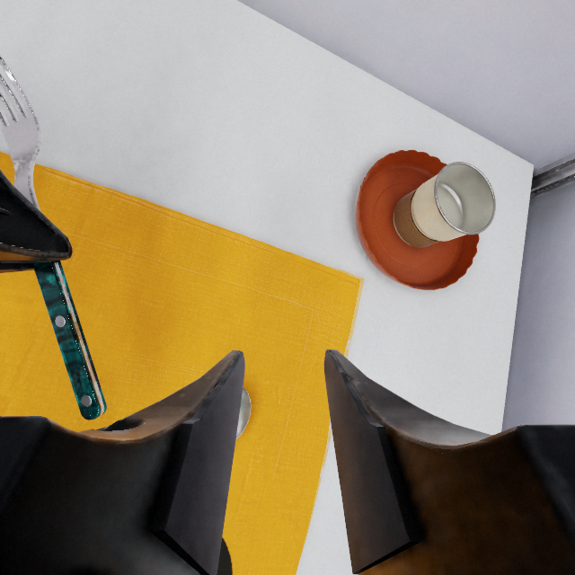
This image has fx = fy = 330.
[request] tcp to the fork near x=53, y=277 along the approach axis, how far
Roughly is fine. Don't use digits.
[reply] two inches
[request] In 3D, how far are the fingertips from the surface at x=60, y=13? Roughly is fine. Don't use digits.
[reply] sixteen inches
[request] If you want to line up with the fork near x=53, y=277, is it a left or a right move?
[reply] left
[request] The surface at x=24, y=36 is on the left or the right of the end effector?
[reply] left
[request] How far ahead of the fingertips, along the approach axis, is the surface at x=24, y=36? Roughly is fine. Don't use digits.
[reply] twelve inches
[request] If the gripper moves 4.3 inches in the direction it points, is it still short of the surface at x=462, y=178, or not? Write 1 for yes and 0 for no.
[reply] 1
